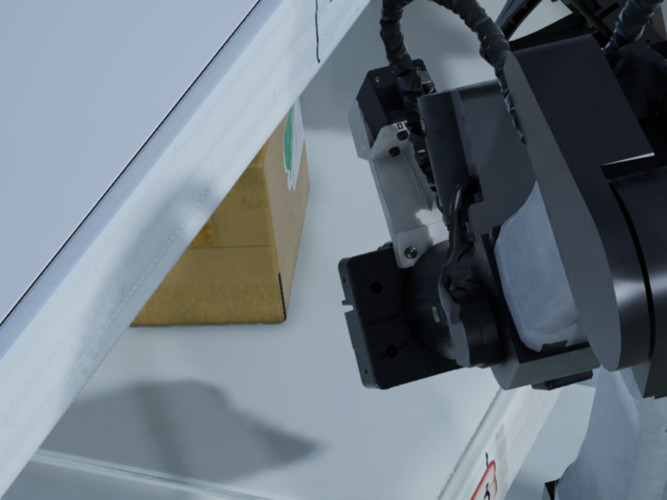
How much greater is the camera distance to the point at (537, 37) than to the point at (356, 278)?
0.30 m
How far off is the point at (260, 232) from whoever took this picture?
1.53 m
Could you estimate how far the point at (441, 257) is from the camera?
1.32 m
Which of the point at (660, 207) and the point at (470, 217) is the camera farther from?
the point at (470, 217)
